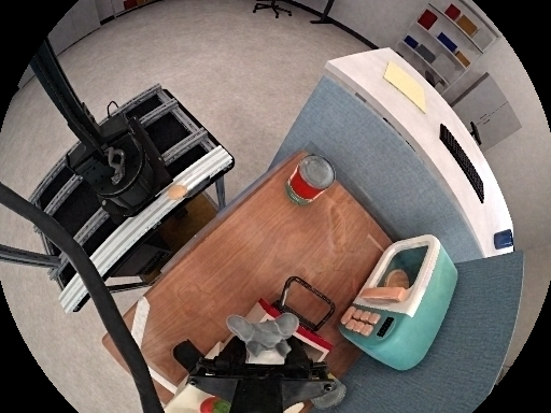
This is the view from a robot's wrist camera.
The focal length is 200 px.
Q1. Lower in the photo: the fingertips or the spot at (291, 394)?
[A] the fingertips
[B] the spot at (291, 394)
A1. B

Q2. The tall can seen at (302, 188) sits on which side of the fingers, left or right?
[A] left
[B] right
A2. B

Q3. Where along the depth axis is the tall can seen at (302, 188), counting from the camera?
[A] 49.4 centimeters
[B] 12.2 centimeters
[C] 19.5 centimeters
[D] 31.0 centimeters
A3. D

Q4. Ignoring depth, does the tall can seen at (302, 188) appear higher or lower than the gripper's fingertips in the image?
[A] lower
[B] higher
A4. B

